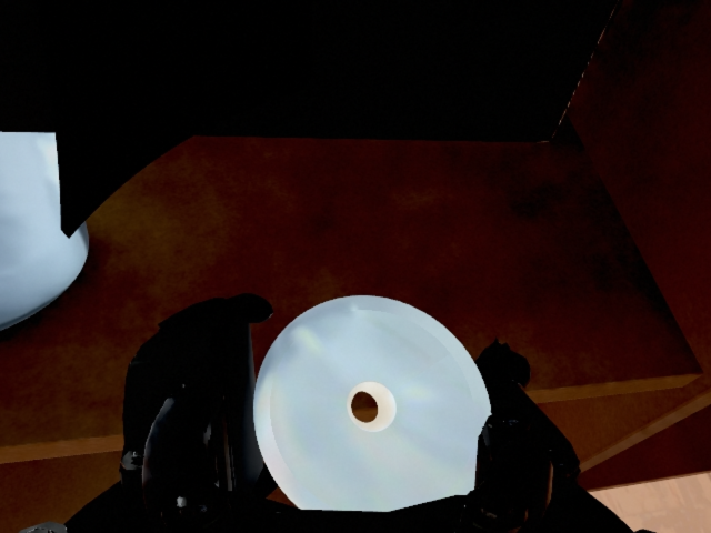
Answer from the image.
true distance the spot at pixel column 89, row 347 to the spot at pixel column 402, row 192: 0.203 m.
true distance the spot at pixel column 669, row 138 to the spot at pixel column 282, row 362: 0.308 m.
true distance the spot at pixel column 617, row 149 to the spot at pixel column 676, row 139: 0.055 m.
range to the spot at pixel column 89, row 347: 0.267 m.
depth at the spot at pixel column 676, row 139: 0.318 m.
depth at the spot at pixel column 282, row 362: 0.125 m.
